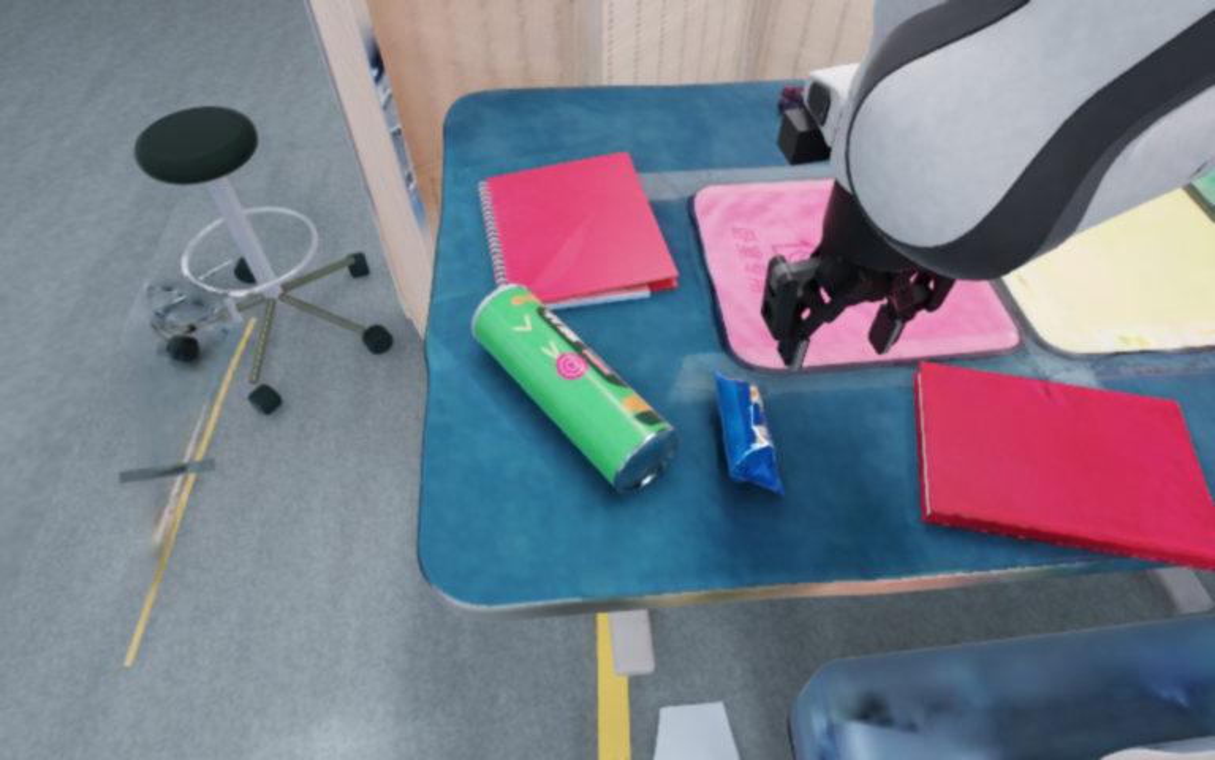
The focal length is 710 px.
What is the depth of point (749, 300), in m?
0.714
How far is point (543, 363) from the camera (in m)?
0.591
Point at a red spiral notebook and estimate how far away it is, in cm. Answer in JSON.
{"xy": [557, 244], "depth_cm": 75.5}
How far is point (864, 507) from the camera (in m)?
0.578
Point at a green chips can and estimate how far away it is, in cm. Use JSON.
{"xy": [628, 452], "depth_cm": 53.7}
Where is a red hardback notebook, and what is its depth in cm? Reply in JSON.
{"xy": [1038, 475], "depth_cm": 57.5}
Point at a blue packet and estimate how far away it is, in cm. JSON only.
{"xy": [752, 436], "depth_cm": 56.4}
